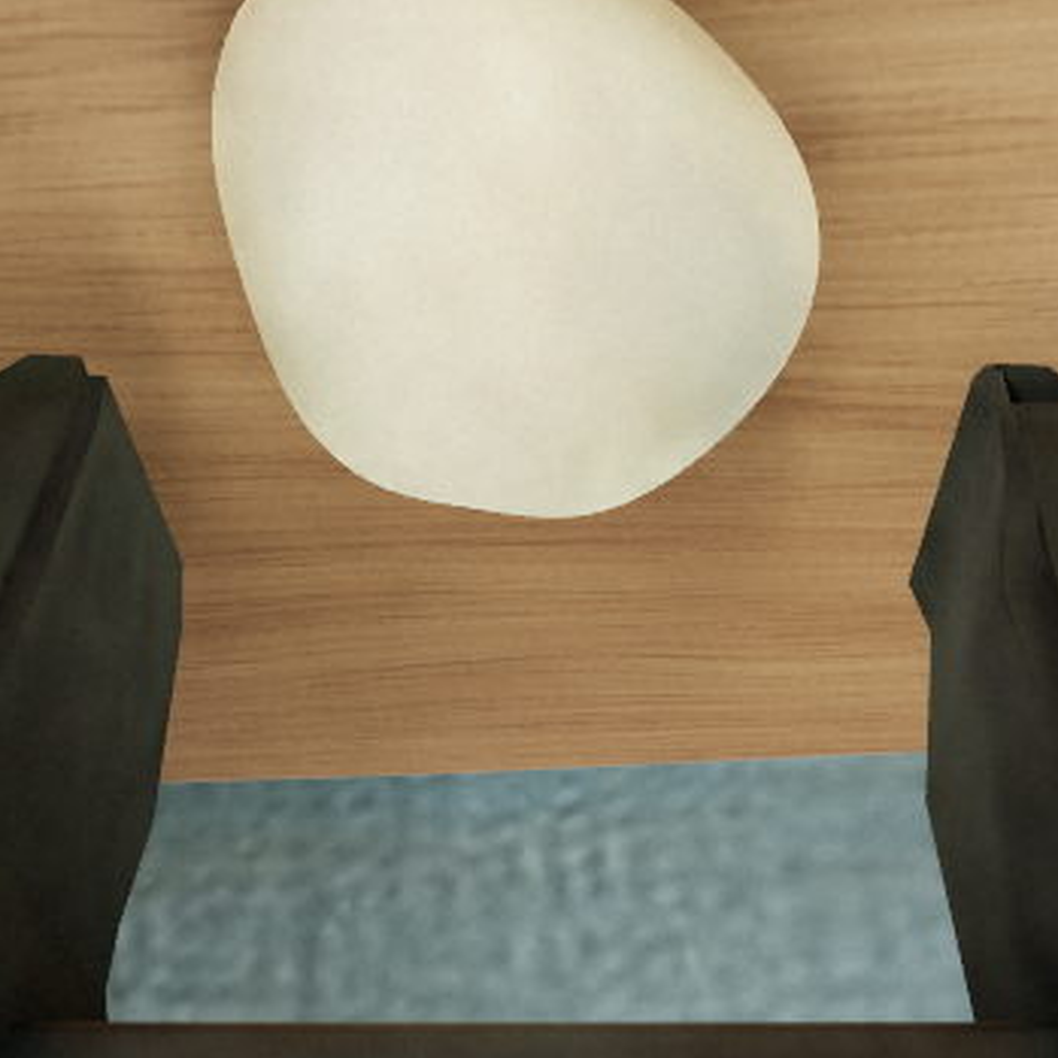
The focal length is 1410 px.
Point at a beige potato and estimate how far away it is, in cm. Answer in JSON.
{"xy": [577, 256], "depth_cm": 8.8}
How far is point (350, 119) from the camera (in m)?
0.085
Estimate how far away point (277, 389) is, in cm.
14.5
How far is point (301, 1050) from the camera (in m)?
0.067
